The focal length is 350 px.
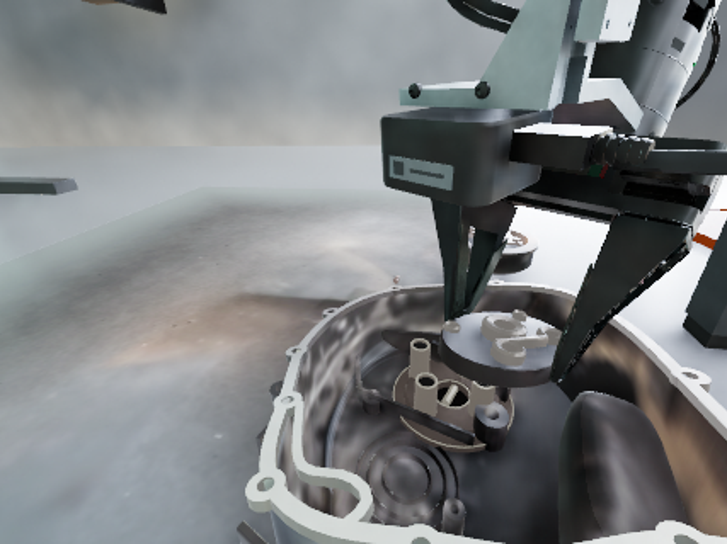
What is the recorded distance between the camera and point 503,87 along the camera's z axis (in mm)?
91

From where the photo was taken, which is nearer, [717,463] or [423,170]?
[423,170]

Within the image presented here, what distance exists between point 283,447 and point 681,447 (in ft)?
0.624

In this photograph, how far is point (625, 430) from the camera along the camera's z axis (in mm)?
179

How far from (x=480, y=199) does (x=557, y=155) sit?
0.021 m

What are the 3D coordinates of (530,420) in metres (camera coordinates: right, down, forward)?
(0.126, 0.113, 0.265)

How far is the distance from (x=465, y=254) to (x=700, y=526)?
151 mm

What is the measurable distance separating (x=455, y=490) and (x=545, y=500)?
5.4cm

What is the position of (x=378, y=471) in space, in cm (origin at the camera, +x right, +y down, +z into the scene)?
(1.0, 13.3, 23.4)

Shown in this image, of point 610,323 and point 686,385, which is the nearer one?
point 686,385

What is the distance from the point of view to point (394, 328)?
0.341 m

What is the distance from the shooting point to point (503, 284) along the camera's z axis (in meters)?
0.317

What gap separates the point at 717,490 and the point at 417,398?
0.154 m

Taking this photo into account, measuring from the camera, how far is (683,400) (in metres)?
0.167

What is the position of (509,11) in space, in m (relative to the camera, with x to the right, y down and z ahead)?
(0.063, -0.113, 0.151)

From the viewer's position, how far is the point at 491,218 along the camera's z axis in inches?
7.51

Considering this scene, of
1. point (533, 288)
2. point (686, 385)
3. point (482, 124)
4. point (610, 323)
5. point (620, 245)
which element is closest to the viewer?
point (482, 124)

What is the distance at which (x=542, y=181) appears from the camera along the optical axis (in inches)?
5.47

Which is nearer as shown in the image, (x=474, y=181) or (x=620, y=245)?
(x=474, y=181)

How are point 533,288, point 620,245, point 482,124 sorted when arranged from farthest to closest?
point 533,288 → point 620,245 → point 482,124

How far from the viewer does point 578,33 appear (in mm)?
75

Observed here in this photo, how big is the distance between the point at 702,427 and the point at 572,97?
15.8cm

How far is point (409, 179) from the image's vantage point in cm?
11.1
